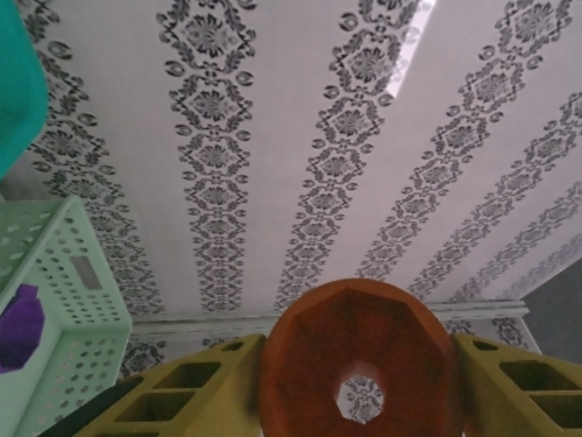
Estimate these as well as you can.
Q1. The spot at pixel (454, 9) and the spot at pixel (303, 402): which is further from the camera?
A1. the spot at pixel (454, 9)

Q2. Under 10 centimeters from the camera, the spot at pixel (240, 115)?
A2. no

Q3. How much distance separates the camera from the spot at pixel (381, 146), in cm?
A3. 33.3 centimeters

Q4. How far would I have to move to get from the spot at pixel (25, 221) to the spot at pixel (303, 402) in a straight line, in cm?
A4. 29.9 centimeters

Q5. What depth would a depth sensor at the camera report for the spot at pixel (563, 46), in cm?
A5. 25.1 centimeters

